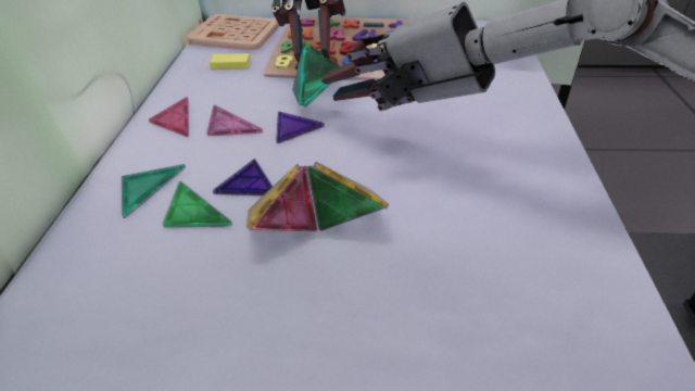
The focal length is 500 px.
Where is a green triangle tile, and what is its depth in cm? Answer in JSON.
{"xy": [342, 199], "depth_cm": 50.6}
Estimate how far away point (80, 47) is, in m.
0.585
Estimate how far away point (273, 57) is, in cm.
82.7
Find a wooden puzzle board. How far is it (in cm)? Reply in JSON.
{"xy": [348, 36], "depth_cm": 88.8}
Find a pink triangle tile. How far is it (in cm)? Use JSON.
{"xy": [295, 201], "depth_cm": 50.7}
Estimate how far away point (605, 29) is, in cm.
40.4
